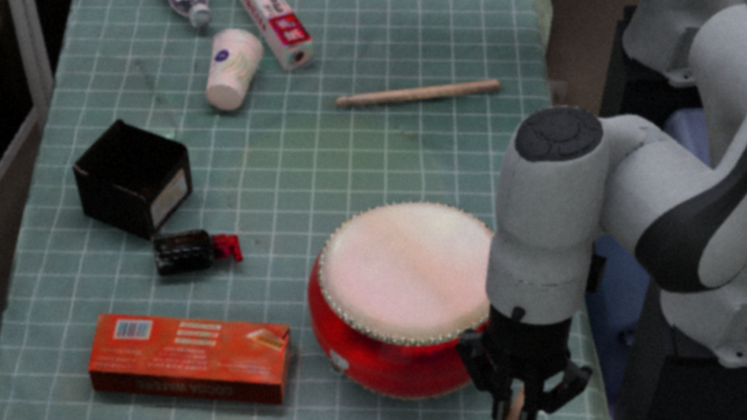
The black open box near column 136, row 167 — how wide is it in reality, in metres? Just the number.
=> 0.15
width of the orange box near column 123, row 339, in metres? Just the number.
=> 0.10
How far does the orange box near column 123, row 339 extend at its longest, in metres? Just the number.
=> 0.23
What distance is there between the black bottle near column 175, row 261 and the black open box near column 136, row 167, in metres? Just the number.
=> 0.21
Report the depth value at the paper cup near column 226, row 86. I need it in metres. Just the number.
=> 1.77
